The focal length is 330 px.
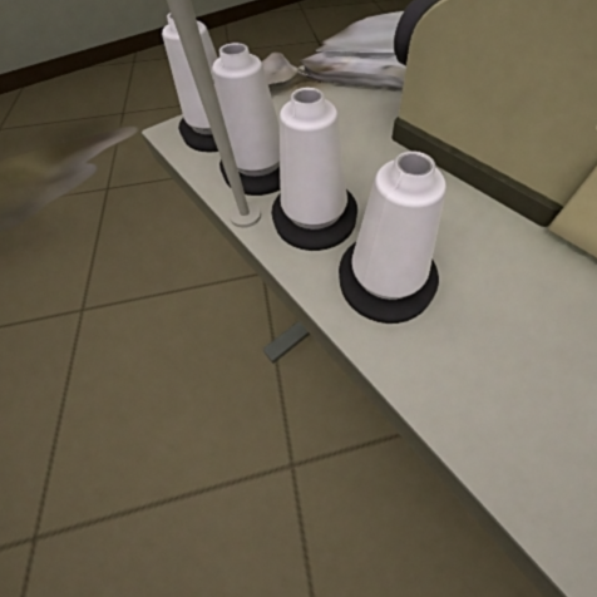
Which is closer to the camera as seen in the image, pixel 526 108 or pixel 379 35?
pixel 526 108

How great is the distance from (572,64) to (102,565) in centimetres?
118.1

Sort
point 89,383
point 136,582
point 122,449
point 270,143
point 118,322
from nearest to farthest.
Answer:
point 270,143 → point 136,582 → point 122,449 → point 89,383 → point 118,322

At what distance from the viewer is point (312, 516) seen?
0.860m

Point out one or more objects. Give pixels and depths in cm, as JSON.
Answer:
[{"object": "cream overlock sewing machine", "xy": [536, 14], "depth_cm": 20.5}]

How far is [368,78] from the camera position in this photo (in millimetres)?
436

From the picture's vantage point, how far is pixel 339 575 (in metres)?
0.805

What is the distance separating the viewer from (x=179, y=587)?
2.733 ft

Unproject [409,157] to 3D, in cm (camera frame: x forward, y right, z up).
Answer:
(18.7, 6.8, 8.6)

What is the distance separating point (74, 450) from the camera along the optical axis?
991 millimetres

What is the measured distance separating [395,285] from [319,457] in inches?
31.01

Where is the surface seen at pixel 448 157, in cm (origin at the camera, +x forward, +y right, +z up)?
(33.7, 16.6, 15.7)

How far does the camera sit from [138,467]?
95.5 cm

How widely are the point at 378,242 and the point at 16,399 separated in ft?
4.064

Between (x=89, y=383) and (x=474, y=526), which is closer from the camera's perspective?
(x=474, y=526)

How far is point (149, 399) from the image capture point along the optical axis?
3.392 feet

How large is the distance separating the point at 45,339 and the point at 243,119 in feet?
3.826

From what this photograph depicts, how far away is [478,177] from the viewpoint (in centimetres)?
32.4
